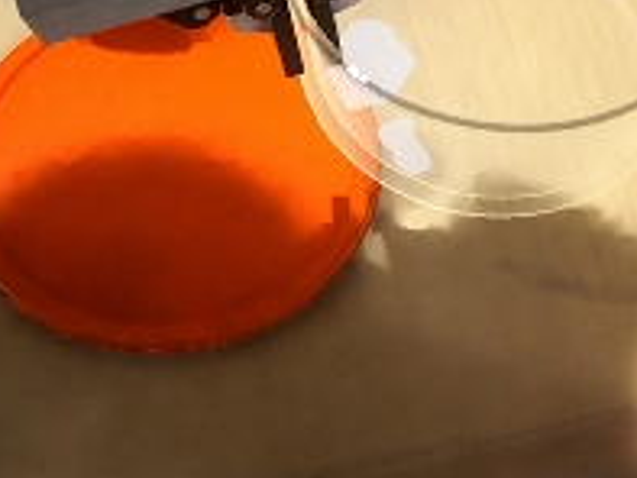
From the viewpoint of this photo, the point at (363, 402) is 507 millimeters away.
The distance between the lens and the point at (457, 450) is 498 millimeters.
Relative to the camera, the point at (182, 276) sits at a depth of 523 millimeters.
distance from the point at (457, 450) to the point at (363, 402) is roughly 37 millimeters
